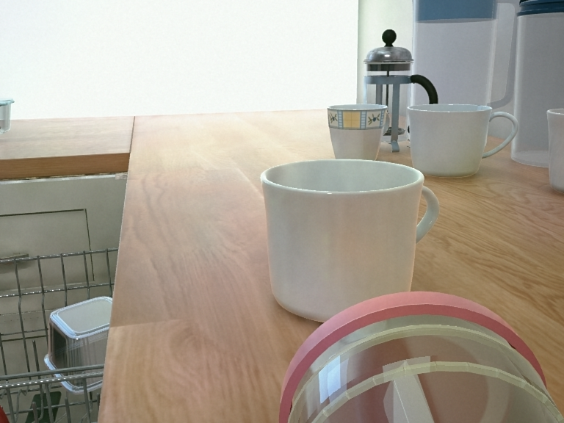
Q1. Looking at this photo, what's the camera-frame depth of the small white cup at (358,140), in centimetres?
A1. Around 75.4 centimetres.

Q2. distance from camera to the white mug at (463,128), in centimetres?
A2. Roughly 66.3 centimetres.

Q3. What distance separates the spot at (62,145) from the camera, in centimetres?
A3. Estimated at 101.2 centimetres.

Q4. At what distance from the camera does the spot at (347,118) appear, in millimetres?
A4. Approximately 746 millimetres.

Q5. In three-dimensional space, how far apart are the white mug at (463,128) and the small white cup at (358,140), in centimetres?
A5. They're about 14.5 centimetres apart.

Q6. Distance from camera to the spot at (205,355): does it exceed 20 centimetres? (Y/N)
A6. Y

